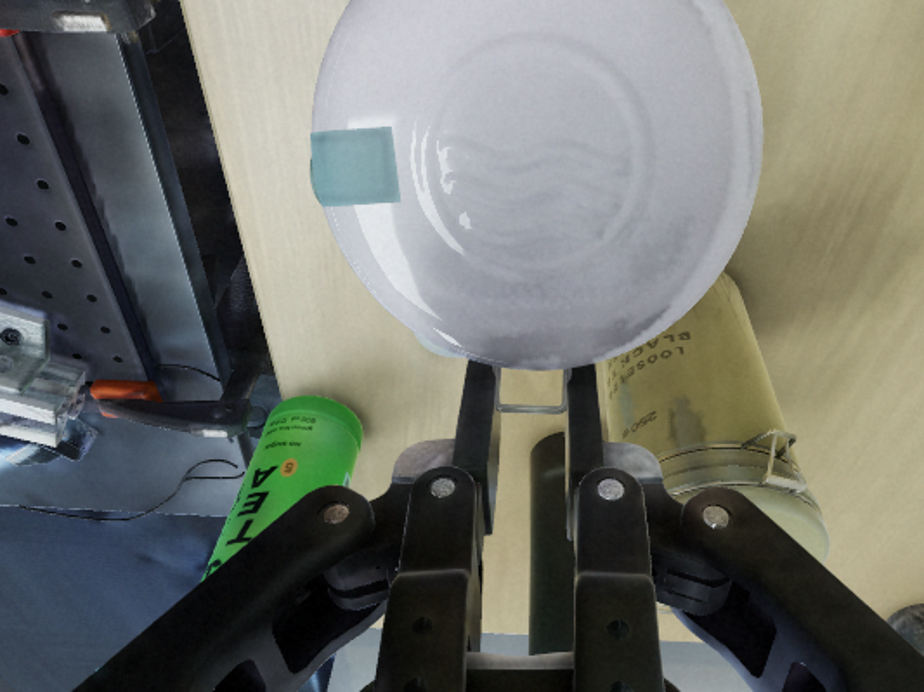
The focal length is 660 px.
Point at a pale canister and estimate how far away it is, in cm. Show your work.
Position in the image: (524, 156)
Opposite edges: (322, 207), (751, 207)
Span in pixels = 751 - 322 = 429 px
Actual span ≈ 8.9 cm
Depth = focal length · actual span / span in pixels = 660 · 8.9 / 429 = 13.7 cm
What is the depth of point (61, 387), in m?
0.431
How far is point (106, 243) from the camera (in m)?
0.387
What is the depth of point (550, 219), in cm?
13.7
